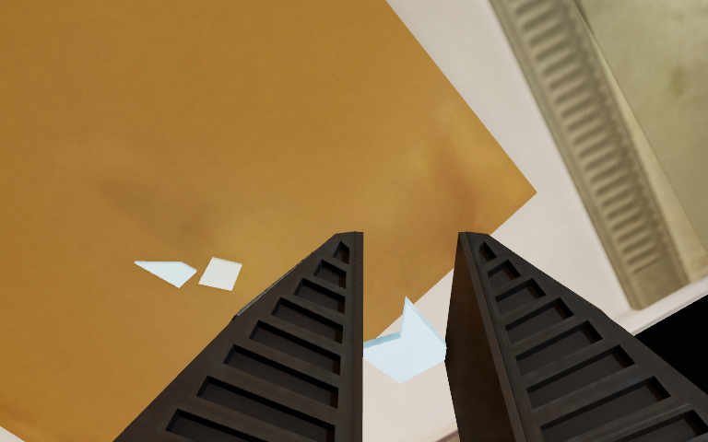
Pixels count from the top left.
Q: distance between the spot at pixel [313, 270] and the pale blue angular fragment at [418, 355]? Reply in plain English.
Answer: Roughly 0.031 metres in a straight line.
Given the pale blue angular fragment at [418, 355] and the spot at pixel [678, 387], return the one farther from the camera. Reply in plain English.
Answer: The pale blue angular fragment at [418, 355] is further.
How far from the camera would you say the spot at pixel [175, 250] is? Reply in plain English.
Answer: That's 0.225 metres.
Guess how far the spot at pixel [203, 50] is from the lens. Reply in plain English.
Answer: Maybe 0.201 metres.
